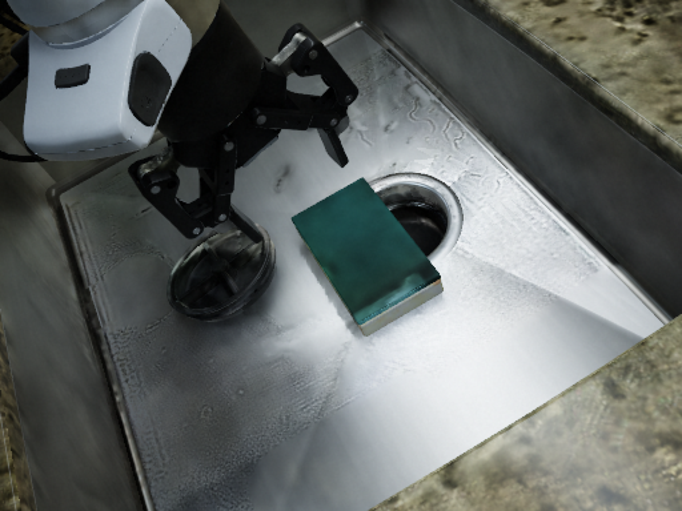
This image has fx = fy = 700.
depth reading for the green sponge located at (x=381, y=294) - 52.2 centimeters
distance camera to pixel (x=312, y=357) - 54.4 centimeters
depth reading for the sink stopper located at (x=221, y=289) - 58.9 centimeters
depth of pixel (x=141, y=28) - 31.0 centimeters
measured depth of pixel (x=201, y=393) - 54.8 centimeters
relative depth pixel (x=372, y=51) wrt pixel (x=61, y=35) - 41.6 centimeters
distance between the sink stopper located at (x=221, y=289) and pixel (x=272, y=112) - 21.1 centimeters
